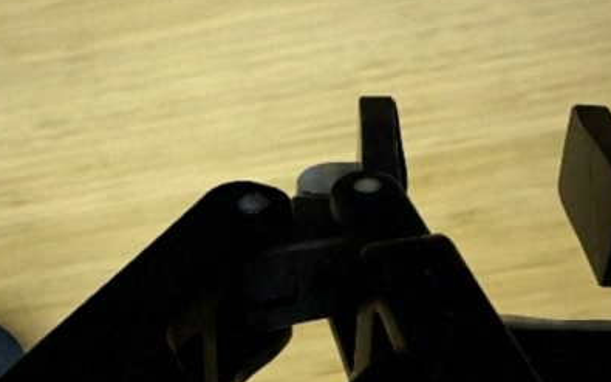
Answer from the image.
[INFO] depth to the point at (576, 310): 44.3cm
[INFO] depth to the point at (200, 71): 41.5cm
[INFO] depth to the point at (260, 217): 11.9cm
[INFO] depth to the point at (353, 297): 13.1cm
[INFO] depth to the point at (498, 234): 43.2cm
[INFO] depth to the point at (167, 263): 10.8cm
